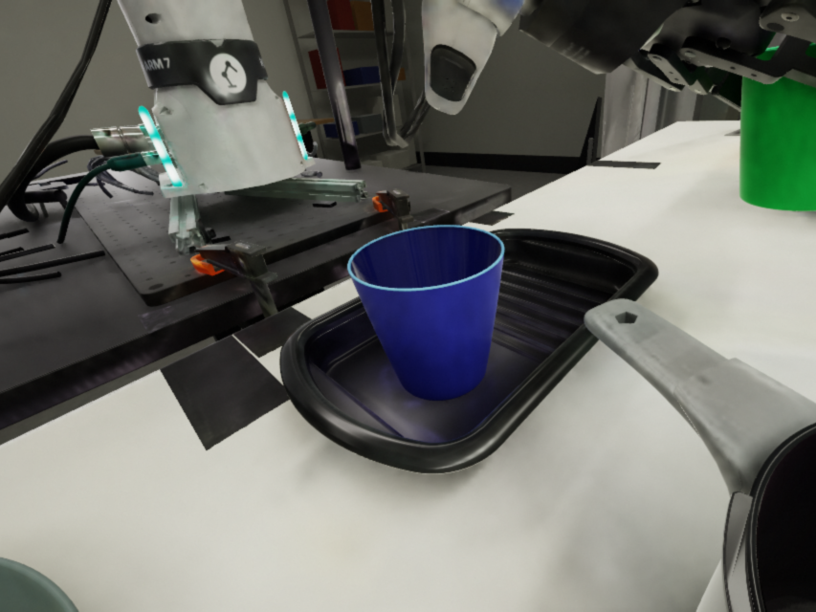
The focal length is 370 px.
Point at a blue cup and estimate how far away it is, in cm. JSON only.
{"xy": [443, 354], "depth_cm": 17.9}
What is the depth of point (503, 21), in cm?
15.3
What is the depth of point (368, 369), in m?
0.235
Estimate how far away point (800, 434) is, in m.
0.080
